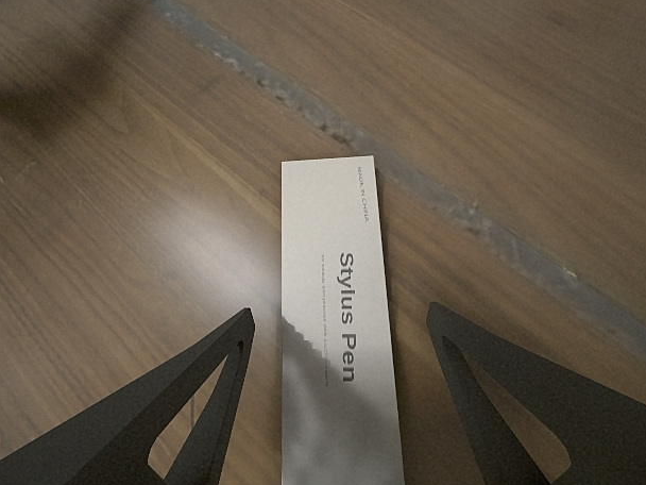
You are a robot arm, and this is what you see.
### the depth at the white flat box at (325, 258) in mm? Number only.
123

### Which is closer to the camera if you compare point (295, 455) and point (82, 52)?
point (295, 455)

### Which of these two is further from the camera: point (10, 140), point (312, 469)?
point (10, 140)

### Depth reading at point (431, 216) in mm? Number only.
140

### Taking depth into account, what's the distance between the white flat box at (325, 258) and point (295, 455) in mm? Number only.
97

### Give me the depth of point (526, 71). [mm] Number only.
158

### What is the distance between point (526, 71) and point (10, 140), measured point to point in mm? Number only.
398

### From where this photo was taken, how far away is point (517, 54) in mm? Number only.
161

